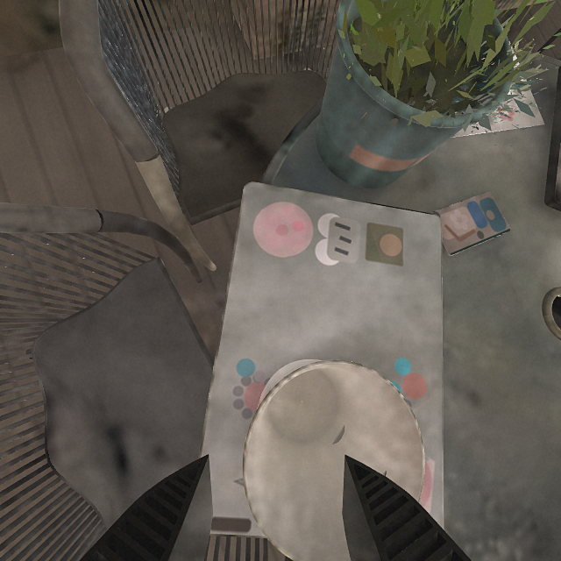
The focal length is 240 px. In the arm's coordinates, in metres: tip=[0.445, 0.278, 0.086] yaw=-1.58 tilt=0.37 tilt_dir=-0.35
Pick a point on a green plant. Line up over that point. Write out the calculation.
Green plant: at (396, 60)
Spot straight below the gripper: (262, 401)
Error right in the picture ≈ 0.070 m
Error up in the picture ≈ 0.204 m
Picture right, in the arm's axes = (cos(yaw), sin(yaw)) = (cos(-1.58), sin(-1.58)) = (-0.009, -1.000)
Picture up, in the arm's axes = (-sin(yaw), cos(yaw)) = (1.000, -0.009)
Move = error right * picture right + error up * picture up = 0.070 * (-0.009, -1.000) + 0.204 * (1.000, -0.009) = (0.203, -0.072) m
New position = tip + move = (0.445, 0.278) + (0.203, -0.072) = (0.648, 0.206) m
Distance to move = sqrt(0.203^2 + (-0.072)^2) = 0.215 m
Lined up to begin with (within 0.02 m)? 0.215 >= 0.02, so no
